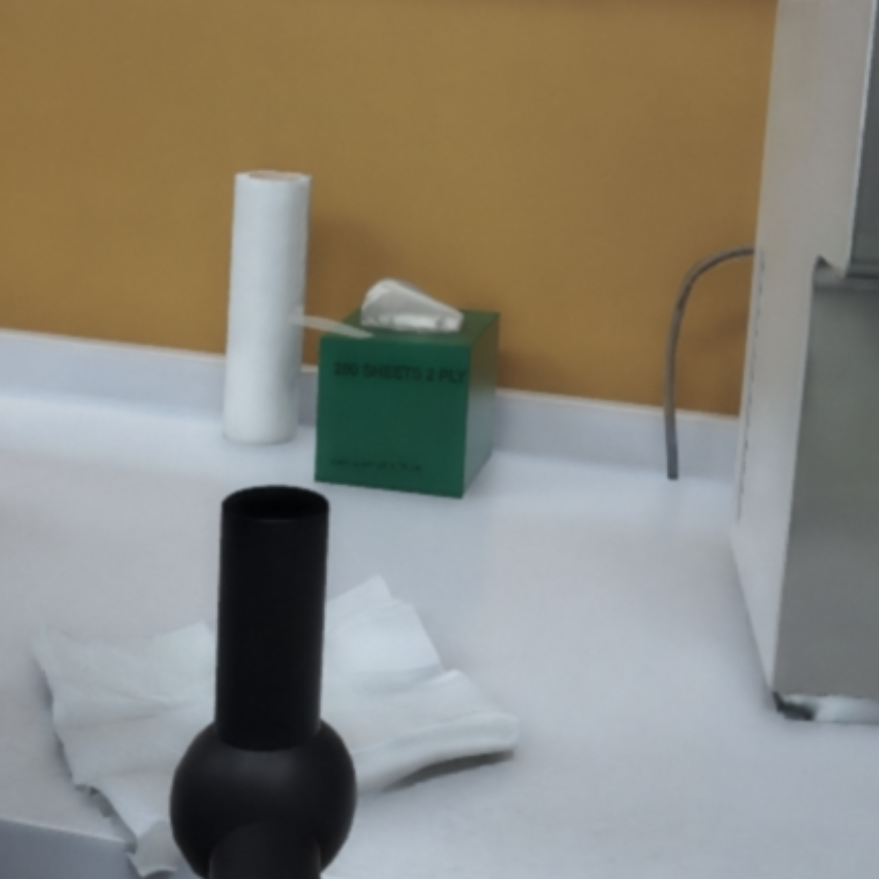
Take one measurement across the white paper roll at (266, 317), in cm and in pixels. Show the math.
Physical size ≈ 22.1 cm
Endpoints: (260, 445), (274, 170)
Size in pixels = √((274 - 260)² + (445 - 170)²) = 275 px
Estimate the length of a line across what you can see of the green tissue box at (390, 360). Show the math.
Physical size ≈ 15.7 cm
Endpoints: (383, 490), (395, 279)
Size in pixels = √((395 - 383)² + (490 - 279)²) = 211 px
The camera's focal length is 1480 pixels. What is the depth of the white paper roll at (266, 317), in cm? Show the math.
Distance = focal length × physical size / size in pixels = 1480 × 22.1 / 275 = 118.9 cm
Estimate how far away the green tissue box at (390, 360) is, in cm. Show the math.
Distance = focal length × physical size / size in pixels = 1480 × 15.7 / 211 = 110.1 cm
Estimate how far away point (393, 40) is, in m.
1.20
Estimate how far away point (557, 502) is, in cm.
110.0
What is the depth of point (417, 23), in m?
1.19
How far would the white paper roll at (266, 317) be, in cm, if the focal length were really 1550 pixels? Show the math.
Distance = focal length × physical size / size in pixels = 1550 × 22.1 / 275 = 124.6 cm
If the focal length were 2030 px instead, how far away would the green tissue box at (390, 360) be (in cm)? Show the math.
Distance = focal length × physical size / size in pixels = 2030 × 15.7 / 211 = 151.0 cm
